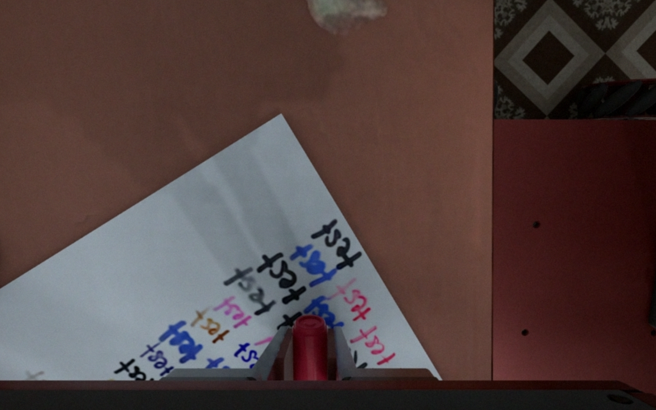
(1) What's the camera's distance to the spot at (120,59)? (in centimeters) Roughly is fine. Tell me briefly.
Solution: Estimated at 16 centimetres.
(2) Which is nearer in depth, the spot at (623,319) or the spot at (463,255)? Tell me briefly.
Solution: The spot at (463,255).
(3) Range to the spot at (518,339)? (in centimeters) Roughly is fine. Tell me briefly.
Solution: Roughly 64 centimetres.
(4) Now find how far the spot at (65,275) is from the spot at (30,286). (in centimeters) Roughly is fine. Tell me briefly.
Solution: Best guess: 2 centimetres.
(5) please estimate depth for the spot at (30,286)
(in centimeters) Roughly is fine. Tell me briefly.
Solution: About 18 centimetres from the camera.
